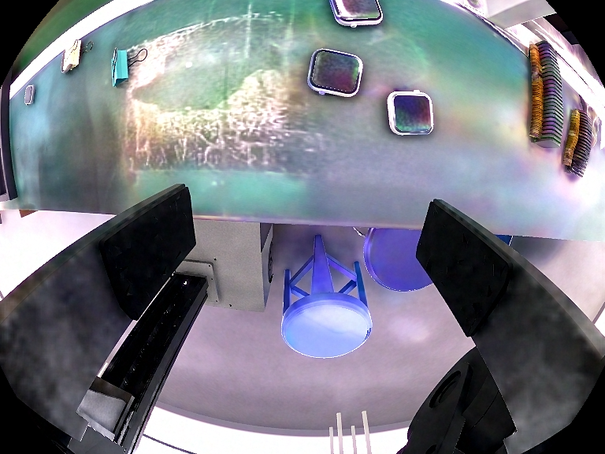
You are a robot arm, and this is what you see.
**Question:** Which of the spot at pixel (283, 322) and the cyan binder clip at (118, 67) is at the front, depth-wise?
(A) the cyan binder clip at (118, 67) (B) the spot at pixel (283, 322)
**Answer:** A

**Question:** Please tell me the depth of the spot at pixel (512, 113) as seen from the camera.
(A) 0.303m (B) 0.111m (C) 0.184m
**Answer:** C

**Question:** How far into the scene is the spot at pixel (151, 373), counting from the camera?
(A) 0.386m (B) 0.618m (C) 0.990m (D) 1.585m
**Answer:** A

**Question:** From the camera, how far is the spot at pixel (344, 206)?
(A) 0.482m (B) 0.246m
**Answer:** B

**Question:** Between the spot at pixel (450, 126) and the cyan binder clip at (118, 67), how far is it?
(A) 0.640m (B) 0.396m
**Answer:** B

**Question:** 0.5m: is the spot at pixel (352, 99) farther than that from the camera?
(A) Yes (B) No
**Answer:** B

